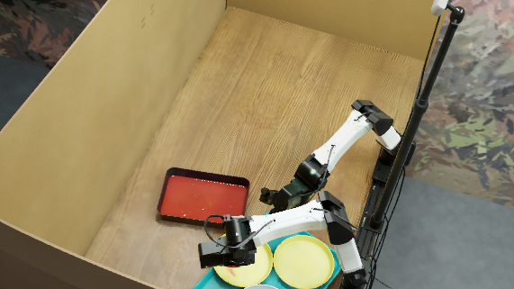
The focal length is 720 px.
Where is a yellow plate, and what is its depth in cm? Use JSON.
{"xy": [304, 265], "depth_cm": 216.7}
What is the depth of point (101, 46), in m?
1.759
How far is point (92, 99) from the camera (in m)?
1.806
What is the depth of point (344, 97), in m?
2.619
